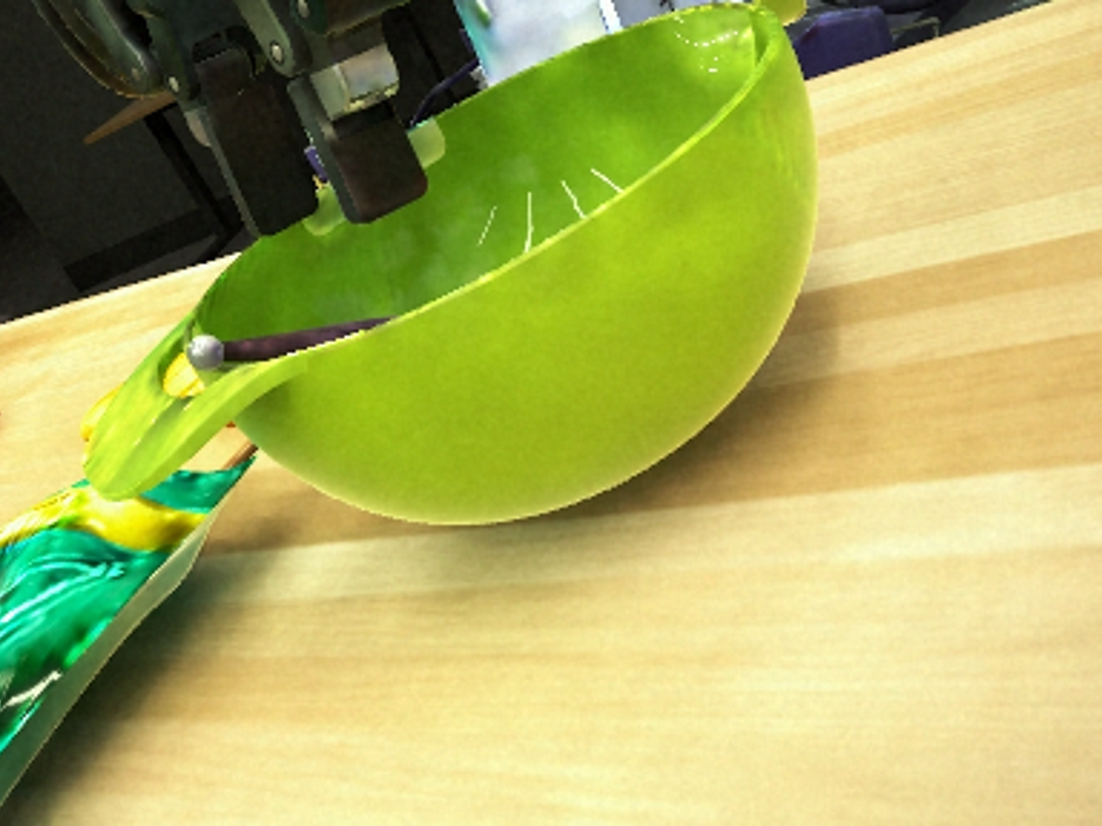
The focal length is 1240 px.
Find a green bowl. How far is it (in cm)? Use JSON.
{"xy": [667, 184], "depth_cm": 27.2}
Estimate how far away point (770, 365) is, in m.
0.363
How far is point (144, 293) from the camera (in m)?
0.869
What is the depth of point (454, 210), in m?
0.444
